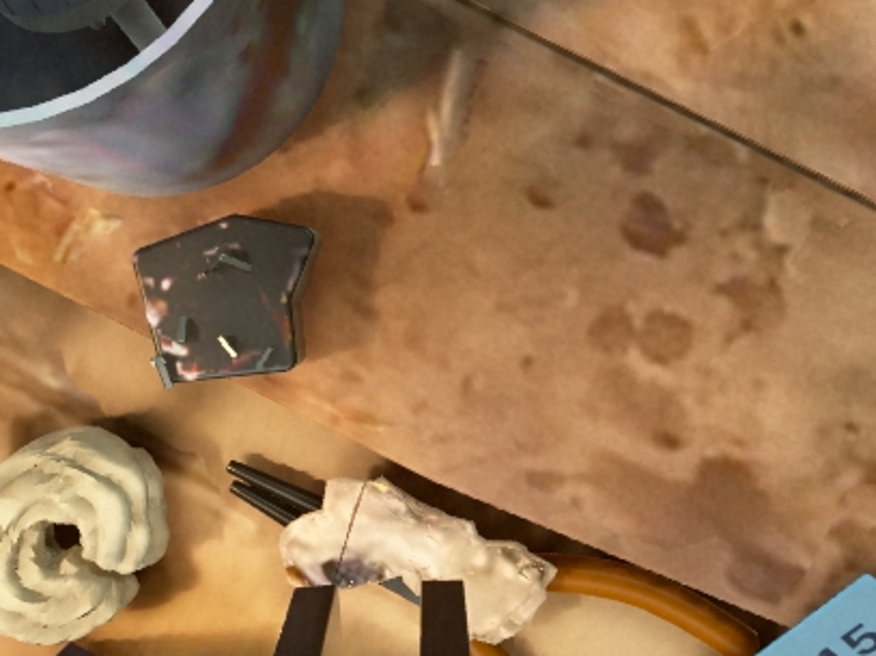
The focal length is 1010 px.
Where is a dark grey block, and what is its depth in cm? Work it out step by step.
Pixel: (250, 328)
Opposite edges: (144, 309), (305, 285)
Apparent span = sqrt((305 - 144)**2 + (309 - 285)**2) = 163 px
Real span ~ 3.8 cm
Distance from the camera = focal length * real span / apparent span = 1010 * 3.8 / 163 = 23.5 cm
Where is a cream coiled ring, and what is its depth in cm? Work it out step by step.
Pixel: (18, 560)
Opposite edges: (12, 456), (113, 615)
Apparent span = sqrt((113 - 12)**2 + (615 - 456)**2) = 188 px
Real span ~ 4.9 cm
Distance from the camera = focal length * real span / apparent span = 1010 * 4.9 / 188 = 26.3 cm
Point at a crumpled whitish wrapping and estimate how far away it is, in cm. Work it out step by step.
Pixel: (334, 549)
Opposite edges: (297, 518), (546, 595)
Apparent span = sqrt((546 - 297)**2 + (595 - 518)**2) = 261 px
Real span ~ 7.0 cm
Distance from the camera = focal length * real span / apparent span = 1010 * 7.0 / 261 = 27.1 cm
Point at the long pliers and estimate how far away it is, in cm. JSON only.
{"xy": [735, 635], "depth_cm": 27.8}
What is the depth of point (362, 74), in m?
0.247
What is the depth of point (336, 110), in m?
0.248
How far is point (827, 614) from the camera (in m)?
0.256
